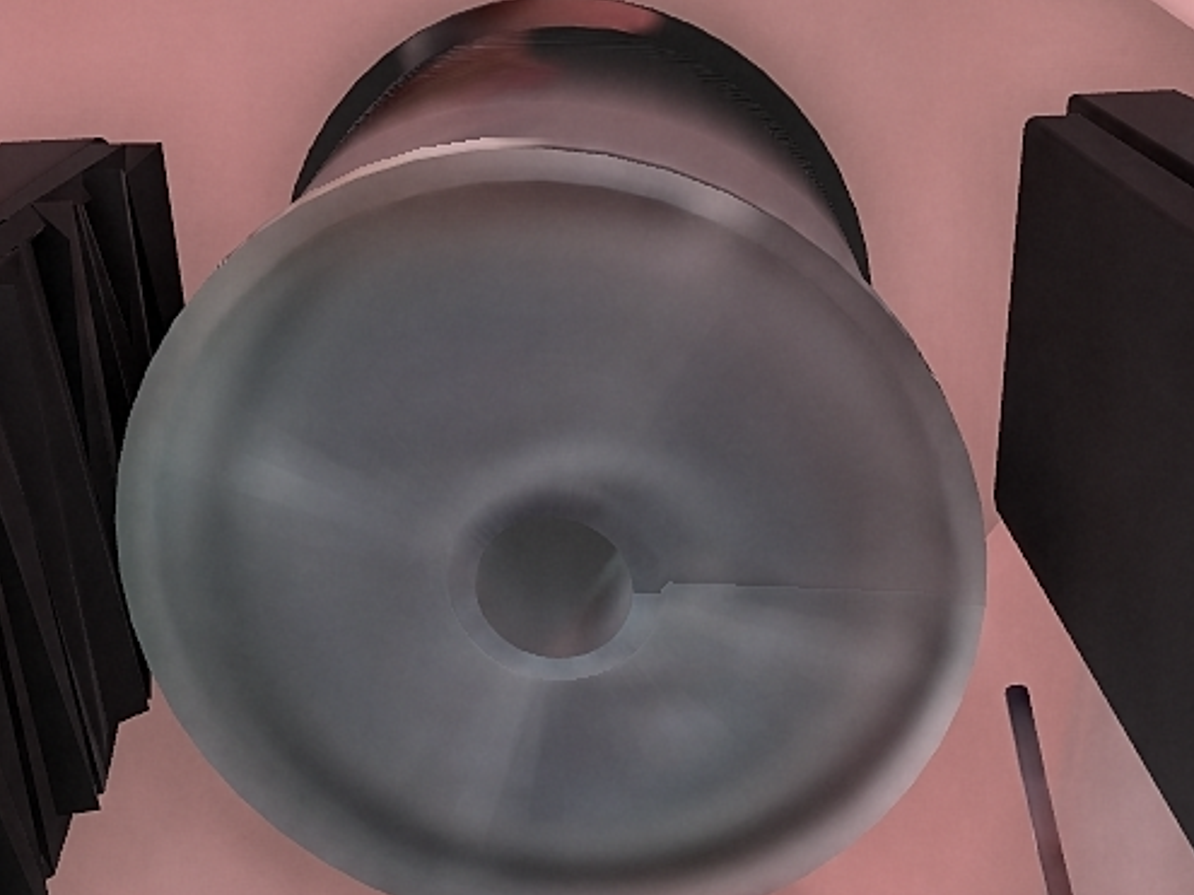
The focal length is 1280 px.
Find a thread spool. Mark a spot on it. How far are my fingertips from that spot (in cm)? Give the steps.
Where the fingertips would meet: at (595, 338), depth ≈ 8.2 cm
Thread spool: at (700, 580), depth ≈ 7.0 cm
Forward = object depth − fingertip depth = 7.0 − 8.2 = -1.2 cm
Right of the fingertips ≈ 0.6 cm
Down from the fingertips ≈ 1.3 cm
Total distance = √(forward² + right² + down²) = √((-1.2)² + 0.6² + 1.3²) = 1.9 cm
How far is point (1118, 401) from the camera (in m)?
0.064
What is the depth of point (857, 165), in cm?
10.1
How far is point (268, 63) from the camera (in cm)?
9.9
